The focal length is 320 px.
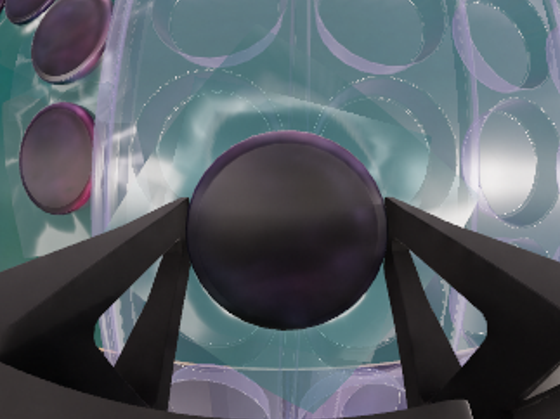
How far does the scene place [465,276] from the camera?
5.3 centimetres

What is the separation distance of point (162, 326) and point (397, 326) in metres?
0.07

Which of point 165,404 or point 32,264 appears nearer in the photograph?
point 32,264

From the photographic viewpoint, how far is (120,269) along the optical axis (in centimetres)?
5.5

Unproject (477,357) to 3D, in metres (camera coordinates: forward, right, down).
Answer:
(0.047, 0.036, 0.028)

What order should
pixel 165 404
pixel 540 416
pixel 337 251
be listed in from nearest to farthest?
pixel 540 416 → pixel 165 404 → pixel 337 251

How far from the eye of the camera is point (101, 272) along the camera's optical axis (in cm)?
4.9

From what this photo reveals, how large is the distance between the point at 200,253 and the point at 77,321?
54 mm

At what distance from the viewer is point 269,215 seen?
9.4cm

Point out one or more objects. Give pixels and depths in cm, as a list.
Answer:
- black round lid (283, 225): 9.4 cm

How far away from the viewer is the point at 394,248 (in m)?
0.09

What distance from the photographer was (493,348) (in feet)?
0.14

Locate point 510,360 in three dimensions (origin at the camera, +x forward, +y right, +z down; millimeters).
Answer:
(38, 37, 25)

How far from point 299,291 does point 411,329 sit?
35 millimetres

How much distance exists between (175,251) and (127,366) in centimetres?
3.7

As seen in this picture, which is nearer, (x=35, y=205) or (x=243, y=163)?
(x=243, y=163)

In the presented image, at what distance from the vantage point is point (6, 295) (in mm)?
33

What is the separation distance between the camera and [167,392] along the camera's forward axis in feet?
0.25
